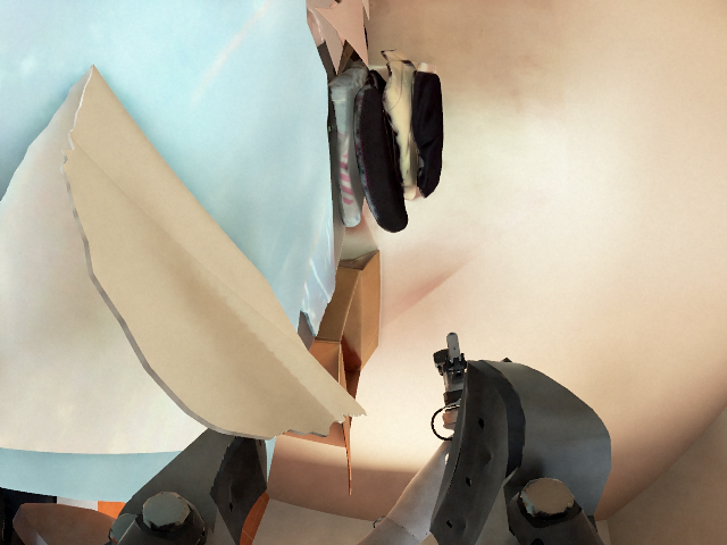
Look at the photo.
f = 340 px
For the creased paper sheet @ (97, 335) and the spot at (82, 77), which is farther from the camera?
Answer:
The creased paper sheet @ (97, 335)
Less than 240 mm between the lens and the black folded garment @ (376, 170)?
Answer:
No
Along the viewing direction, how far away is the spot at (27, 186)?
Answer:
70 mm
When you look at this photo, can you tell me which of the two, the spot at (93, 295) or the spot at (401, 167), is positioned farther away from the camera that took it?
Answer:
The spot at (401, 167)
At what distance from the camera does the spot at (158, 193) appear?
Answer:
106 mm
what is distance of the spot at (161, 58) to the camera
Answer:
122 mm
